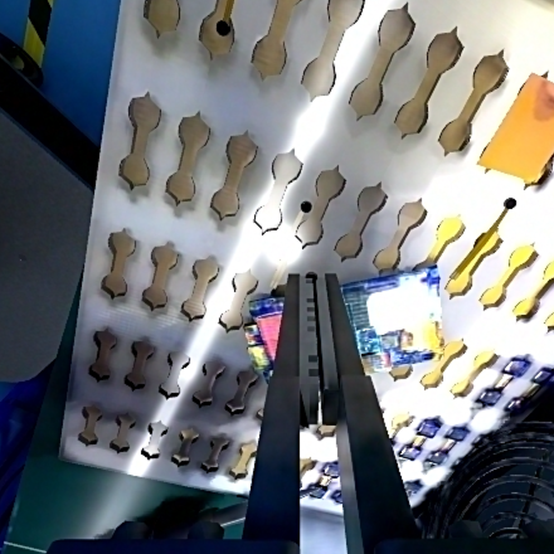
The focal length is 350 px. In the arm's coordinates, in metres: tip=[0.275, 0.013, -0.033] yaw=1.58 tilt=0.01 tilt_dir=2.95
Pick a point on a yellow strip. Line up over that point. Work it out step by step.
Yellow strip: at (513, 203)
Where the gripper would land: (310, 263)
Error right in the picture ≈ 0.066 m
Error up in the picture ≈ 0.023 m
Picture right, in the arm's axes = (cos(yaw), sin(yaw)) = (cos(1.58), sin(1.58)) = (-0.009, 1.000)
Picture up, in the arm's axes = (-sin(yaw), cos(yaw)) = (-1.000, -0.009)
Move = error right * picture right + error up * picture up = 0.066 * (-0.009, 1.000) + 0.023 * (-1.000, -0.009) = (-0.024, 0.066) m
Target = tip + move = (0.275, 0.013) + (-0.024, 0.066) = (0.251, 0.079) m
Distance to move = sqrt((-0.024)^2 + 0.066^2) = 0.070 m
Lined up before the move (within 0.02 m)? 0.070 >= 0.02, so no
